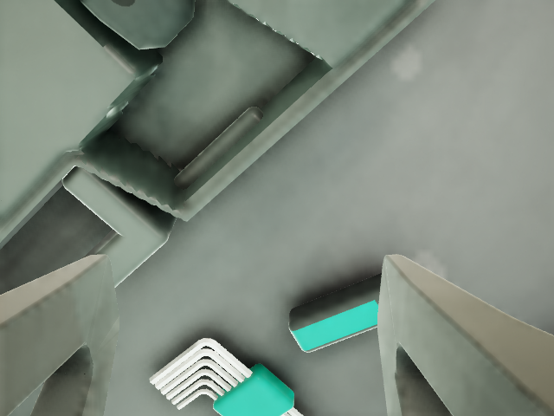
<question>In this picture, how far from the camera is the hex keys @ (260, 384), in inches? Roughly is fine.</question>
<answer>Roughly 8 inches from the viewpoint.</answer>
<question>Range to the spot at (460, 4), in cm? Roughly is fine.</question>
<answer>Depth: 16 centimeters.</answer>
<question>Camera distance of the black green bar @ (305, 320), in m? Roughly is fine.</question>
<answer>Around 0.20 meters.</answer>
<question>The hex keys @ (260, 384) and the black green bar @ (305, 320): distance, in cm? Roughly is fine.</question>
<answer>Estimated: 3 centimeters.</answer>
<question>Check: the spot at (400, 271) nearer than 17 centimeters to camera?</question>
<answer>yep</answer>
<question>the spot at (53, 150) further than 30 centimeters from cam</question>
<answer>nope</answer>
